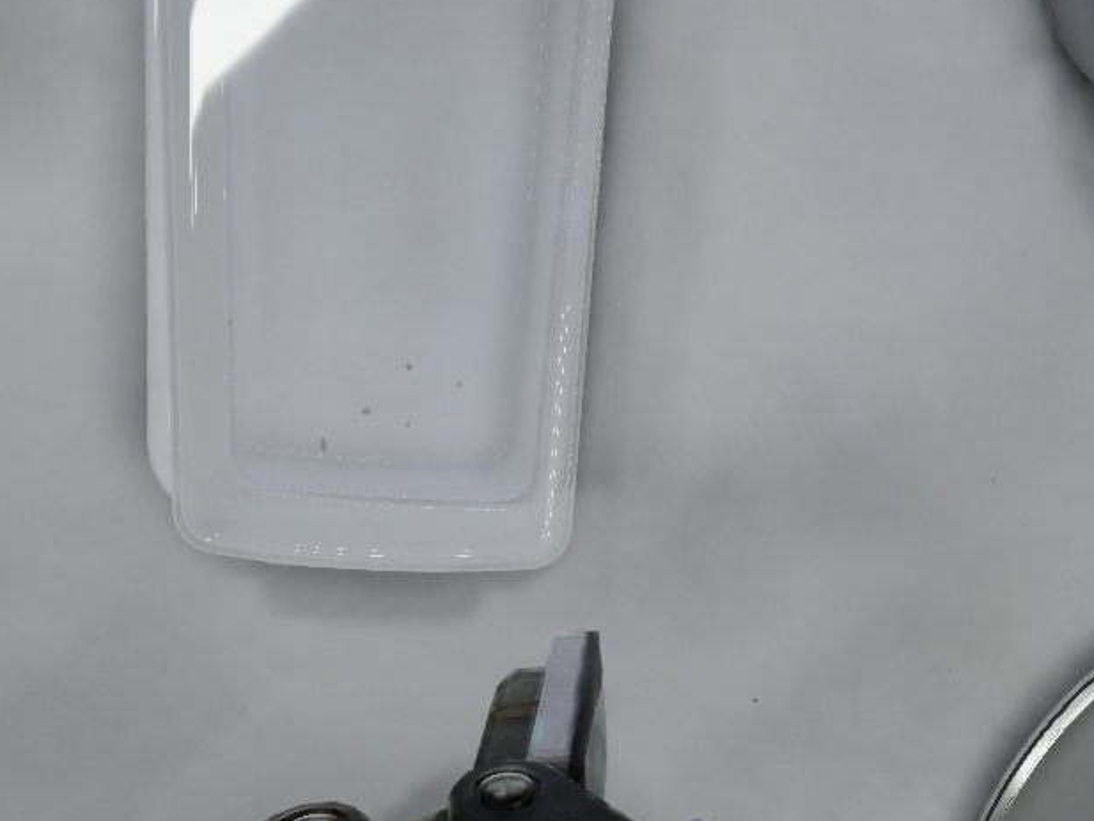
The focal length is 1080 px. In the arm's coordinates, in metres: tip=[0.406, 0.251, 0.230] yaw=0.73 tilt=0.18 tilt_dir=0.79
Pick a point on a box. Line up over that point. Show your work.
Box: at (343, 300)
Spot straight below the gripper: (683, 430)
Gap right in the image ~ -0.080 m
Gap up in the image ~ 0.050 m
Image right, in the arm's axes = (cos(yaw), sin(yaw)) = (cos(0.73), sin(0.73)) = (0.745, 0.667)
Image up, in the arm's axes = (-sin(yaw), cos(yaw)) = (-0.667, 0.745)
Move = gap right * image right + gap up * image up = -0.080 * (0.745, 0.667) + 0.050 * (-0.667, 0.745) = (-0.093, -0.016) m
Target = tip + move = (0.406, 0.251) + (-0.093, -0.016) = (0.313, 0.235) m
Length of the move = sqrt((-0.093)**2 + (-0.016)**2) = 0.094 m
Lined up already (within 0.02 m)? 0.094 >= 0.02, so no
